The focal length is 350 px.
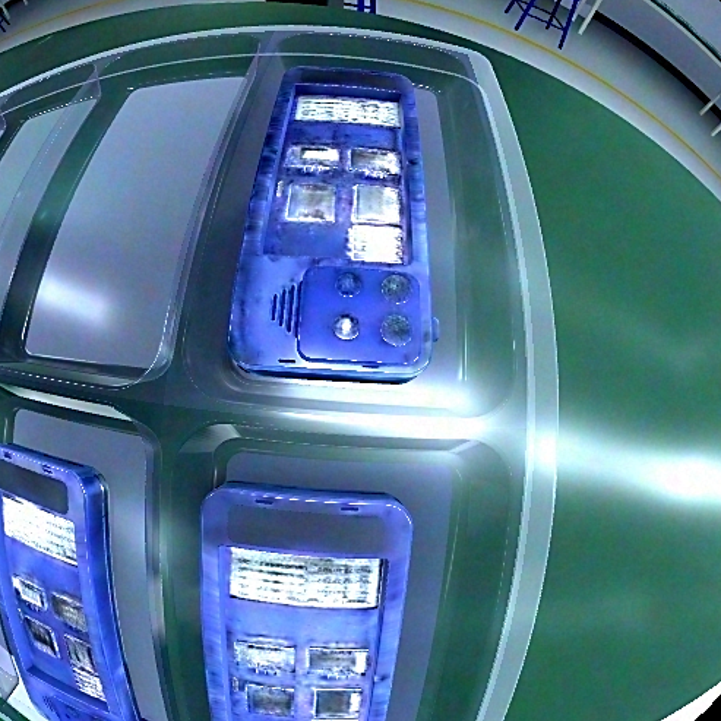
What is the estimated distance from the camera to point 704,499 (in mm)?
110

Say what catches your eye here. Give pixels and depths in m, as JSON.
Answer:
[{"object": "blue phone", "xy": [297, 606], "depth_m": 0.079}]

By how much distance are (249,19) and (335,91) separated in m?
0.12

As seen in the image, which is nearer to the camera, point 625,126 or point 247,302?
point 247,302

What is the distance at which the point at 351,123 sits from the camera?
0.363ft

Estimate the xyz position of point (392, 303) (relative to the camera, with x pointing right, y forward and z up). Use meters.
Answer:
(0.008, 0.090, 0.015)

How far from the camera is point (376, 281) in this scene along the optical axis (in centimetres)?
9.1

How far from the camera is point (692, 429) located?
0.12 m

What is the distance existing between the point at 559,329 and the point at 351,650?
0.12 metres

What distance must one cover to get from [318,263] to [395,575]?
3.35 inches

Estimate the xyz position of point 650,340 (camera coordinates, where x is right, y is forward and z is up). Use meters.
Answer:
(0.130, 0.121, 0.008)

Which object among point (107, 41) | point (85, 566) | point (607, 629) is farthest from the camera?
point (107, 41)

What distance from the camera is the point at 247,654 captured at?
73mm

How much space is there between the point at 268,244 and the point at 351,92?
78 millimetres

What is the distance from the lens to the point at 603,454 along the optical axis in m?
0.11

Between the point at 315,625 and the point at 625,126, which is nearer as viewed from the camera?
the point at 315,625

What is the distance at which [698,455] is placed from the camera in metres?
0.11

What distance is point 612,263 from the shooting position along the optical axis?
0.410 ft
